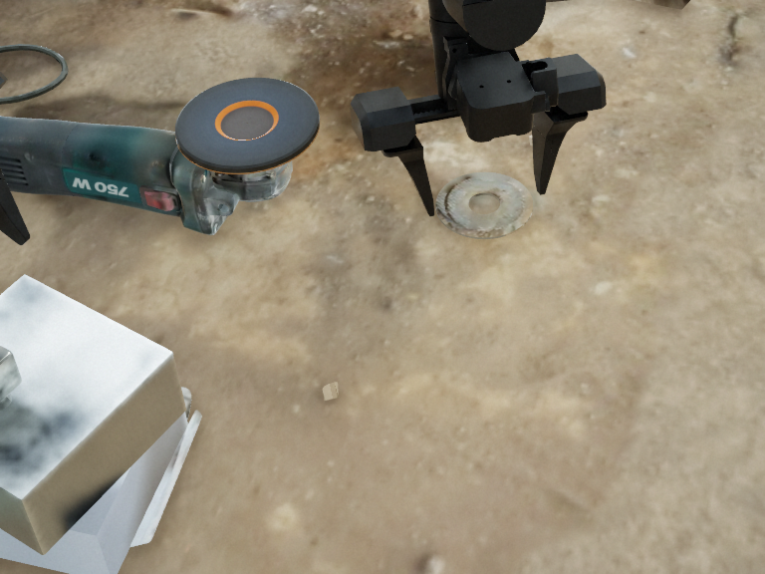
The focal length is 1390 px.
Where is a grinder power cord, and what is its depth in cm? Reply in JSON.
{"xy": [64, 67], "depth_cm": 125.1}
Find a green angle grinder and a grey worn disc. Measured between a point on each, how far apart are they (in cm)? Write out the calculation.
Green angle grinder: pixel (212, 137), depth ≈ 102.6 cm
Grey worn disc: pixel (521, 205), depth ≈ 109.9 cm
Offset in the image plane ≈ 23.9 cm
Depth offset = 109.9 - 102.6 = 7.3 cm
Straight-line distance = sqrt(offset in the image plane^2 + depth offset^2) = sqrt(23.9^2 + 7.3^2) = 25.0 cm
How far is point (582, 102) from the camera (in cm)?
103.8
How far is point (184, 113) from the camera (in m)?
1.049
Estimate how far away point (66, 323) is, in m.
0.880
